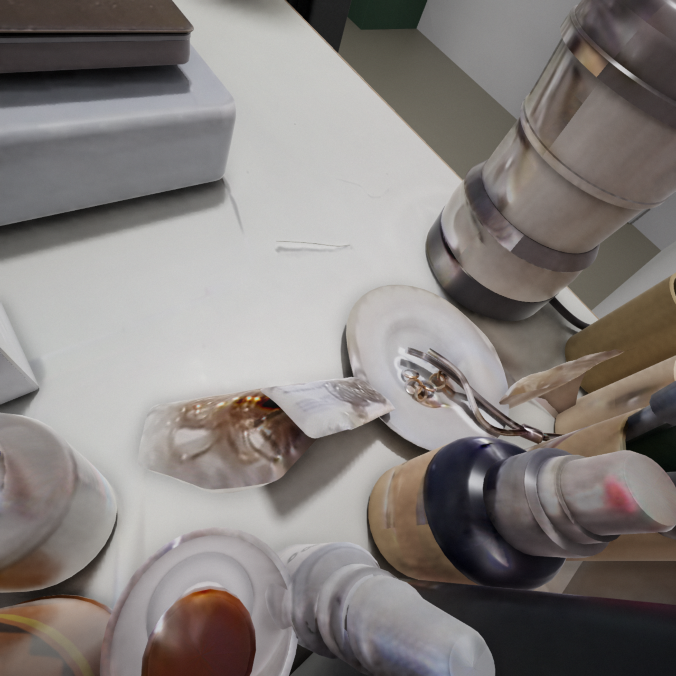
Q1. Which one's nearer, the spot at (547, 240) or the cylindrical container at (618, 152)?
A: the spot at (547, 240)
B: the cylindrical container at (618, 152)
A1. B

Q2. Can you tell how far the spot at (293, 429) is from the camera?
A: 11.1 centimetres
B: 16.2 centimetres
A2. B

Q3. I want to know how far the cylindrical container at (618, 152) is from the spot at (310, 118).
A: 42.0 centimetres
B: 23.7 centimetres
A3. B

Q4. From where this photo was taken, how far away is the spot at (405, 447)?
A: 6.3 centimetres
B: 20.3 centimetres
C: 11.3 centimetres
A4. B

